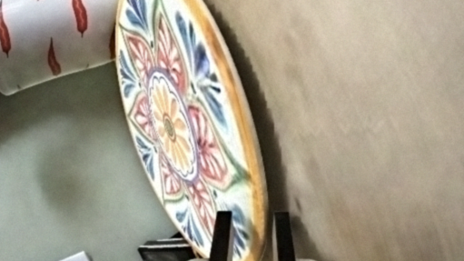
For the tool tip to get to the colourful patterned plate @ 214,135, move it 21 millimeters to the left, 29 millimeters up and 38 millimeters forward.
Seen from the gripper's frame, the fingertips reach the white container @ 64,43 by moving 211 millimeters to the left, 77 millimeters up and 154 millimeters forward.
To land the fingertips on the point at 203,114, translate the gripper 29 millimeters to the left, 35 millimeters up and 53 millimeters forward.
To aim the arm at the point at 195,58, jog it 28 millimeters to the left and 71 millimeters up.
For the fingertips to be even with the point at 108,173, the arm must advance 172 millimeters.
To line up with the point at 108,173, the gripper must shift left.
